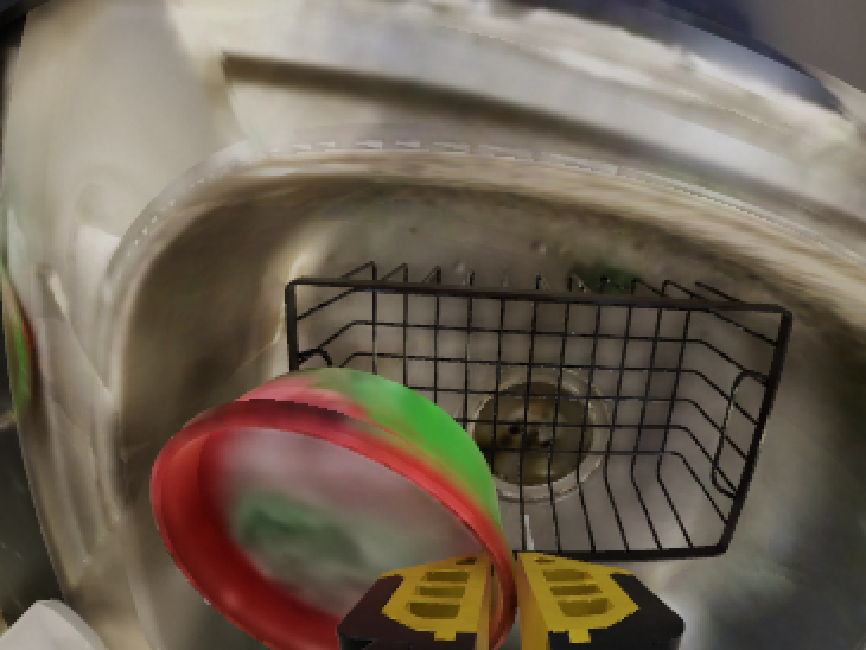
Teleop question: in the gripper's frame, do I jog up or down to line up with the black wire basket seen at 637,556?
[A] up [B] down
B
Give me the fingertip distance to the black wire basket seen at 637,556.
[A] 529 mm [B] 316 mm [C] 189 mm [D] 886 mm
C
